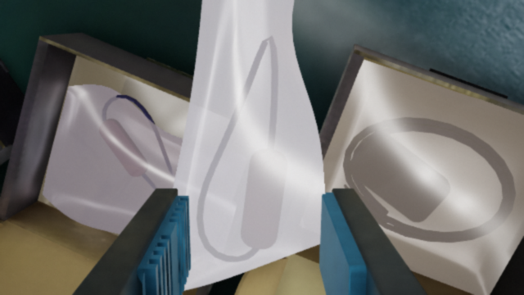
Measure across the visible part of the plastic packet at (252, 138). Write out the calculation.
Physical size ≈ 3.5 cm
Edge pixels: (181, 146), (318, 131)
Size in pixels = √((318 − 181)² + (146 − 131)²) = 138 px
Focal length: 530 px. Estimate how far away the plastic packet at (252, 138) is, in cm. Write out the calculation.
Distance = focal length × physical size ÷ size in pixels = 530 × 3.5 ÷ 138 = 13.4 cm
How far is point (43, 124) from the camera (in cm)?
24.0
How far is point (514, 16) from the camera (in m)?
0.217
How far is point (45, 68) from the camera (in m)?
0.221
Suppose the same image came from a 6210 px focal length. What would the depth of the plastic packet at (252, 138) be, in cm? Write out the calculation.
Distance = focal length × physical size ÷ size in pixels = 6210 × 3.5 ÷ 138 = 157.5 cm
